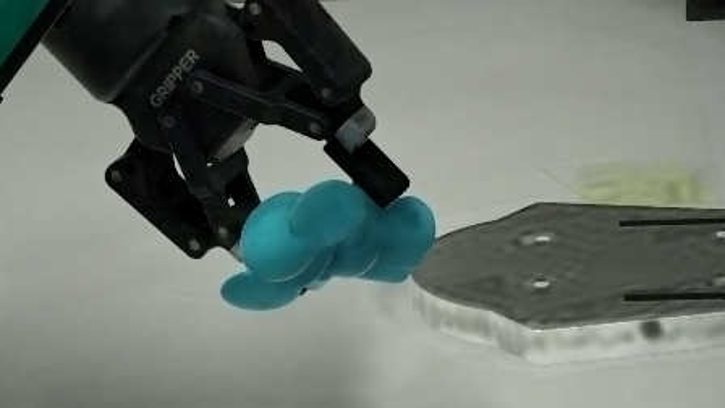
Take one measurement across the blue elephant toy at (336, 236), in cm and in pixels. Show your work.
Physical size ≈ 9.0 cm
Opposite edges: (241, 257), (433, 216)
Apparent size = √((433 − 241)² + (257 − 216)²) = 196 px
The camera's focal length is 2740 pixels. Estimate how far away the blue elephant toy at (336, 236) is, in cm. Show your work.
Depth = focal length × physical size / apparent size = 2740 × 9.0 / 196 = 125.8 cm
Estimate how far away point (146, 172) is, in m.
1.234
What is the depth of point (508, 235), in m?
1.492
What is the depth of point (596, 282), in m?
1.418
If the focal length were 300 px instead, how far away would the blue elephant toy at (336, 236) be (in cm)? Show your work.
Depth = focal length × physical size / apparent size = 300 × 9.0 / 196 = 13.8 cm
